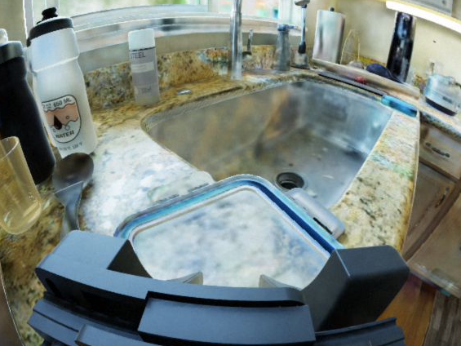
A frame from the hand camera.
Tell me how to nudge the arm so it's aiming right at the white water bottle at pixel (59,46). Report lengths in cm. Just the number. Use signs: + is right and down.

-22.7, -19.7

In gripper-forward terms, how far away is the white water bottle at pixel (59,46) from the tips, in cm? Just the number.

13.3

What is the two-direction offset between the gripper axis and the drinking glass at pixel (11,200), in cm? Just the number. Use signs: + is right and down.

-22.6, -4.2

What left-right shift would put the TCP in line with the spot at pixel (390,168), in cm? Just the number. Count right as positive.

+24.7

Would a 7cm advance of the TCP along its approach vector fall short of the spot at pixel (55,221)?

no

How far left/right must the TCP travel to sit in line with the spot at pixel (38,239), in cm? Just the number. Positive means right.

-21.1

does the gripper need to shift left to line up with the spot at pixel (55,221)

yes

